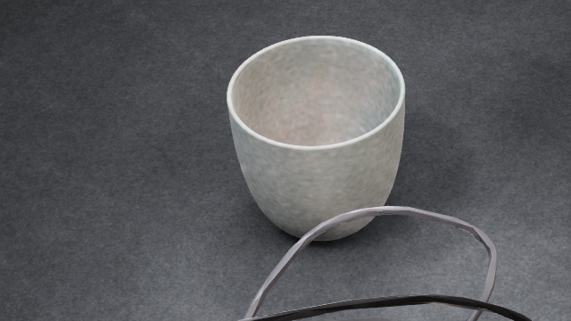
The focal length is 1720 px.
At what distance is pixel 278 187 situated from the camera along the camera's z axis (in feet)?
3.290

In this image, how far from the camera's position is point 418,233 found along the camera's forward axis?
105.6 centimetres

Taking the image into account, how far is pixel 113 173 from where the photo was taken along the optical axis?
1115mm

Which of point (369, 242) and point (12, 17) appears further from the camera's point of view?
point (12, 17)

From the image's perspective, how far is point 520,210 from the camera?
1.065 meters

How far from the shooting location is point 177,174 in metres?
1.111

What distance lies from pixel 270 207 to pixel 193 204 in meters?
0.081

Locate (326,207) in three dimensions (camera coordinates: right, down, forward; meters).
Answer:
(0.024, 0.027, 1.007)

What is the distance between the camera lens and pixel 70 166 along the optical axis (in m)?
1.123

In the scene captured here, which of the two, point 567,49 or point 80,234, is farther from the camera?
point 567,49

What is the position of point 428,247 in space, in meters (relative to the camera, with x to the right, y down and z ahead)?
(0.087, 0.053, 1.046)

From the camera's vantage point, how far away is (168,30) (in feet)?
4.024

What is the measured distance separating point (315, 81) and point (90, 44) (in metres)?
0.221

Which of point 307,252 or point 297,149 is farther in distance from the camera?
point 307,252

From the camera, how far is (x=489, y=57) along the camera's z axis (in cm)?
118.0

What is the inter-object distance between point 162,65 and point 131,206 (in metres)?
0.143

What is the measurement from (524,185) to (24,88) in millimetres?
353

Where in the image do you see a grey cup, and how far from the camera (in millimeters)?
(299, 128), 1086 millimeters
